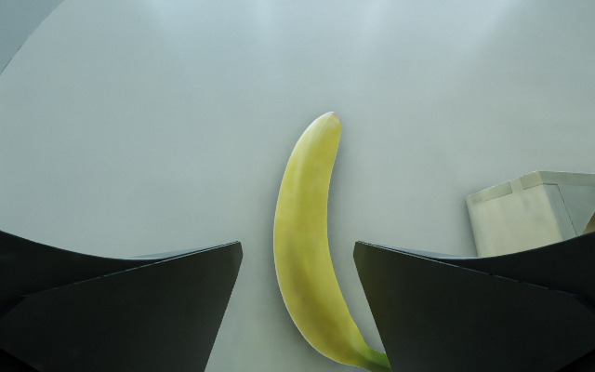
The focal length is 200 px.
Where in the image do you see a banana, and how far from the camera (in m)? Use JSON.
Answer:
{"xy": [306, 228], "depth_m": 0.122}

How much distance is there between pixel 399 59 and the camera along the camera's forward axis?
223 millimetres

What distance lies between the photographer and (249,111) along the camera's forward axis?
19.9cm

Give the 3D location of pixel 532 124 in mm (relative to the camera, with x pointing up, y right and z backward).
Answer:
(59, 225, -195)

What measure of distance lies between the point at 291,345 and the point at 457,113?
247 mm

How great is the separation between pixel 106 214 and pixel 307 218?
0.545 feet

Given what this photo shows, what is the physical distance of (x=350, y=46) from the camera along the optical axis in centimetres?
23.0

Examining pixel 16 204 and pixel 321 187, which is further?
pixel 16 204

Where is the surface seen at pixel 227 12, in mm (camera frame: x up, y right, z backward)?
(212, -86, -249)

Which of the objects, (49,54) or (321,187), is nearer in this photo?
(321,187)

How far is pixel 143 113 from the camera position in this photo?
0.198 meters

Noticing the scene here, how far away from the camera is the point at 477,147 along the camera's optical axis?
18.6cm

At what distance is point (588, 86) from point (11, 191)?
0.555 metres

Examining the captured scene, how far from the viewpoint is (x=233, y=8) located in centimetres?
25.1

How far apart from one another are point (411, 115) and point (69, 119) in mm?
331

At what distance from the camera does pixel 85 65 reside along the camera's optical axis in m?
0.219

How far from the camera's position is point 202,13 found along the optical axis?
9.76 inches

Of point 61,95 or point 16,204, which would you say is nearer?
point 16,204
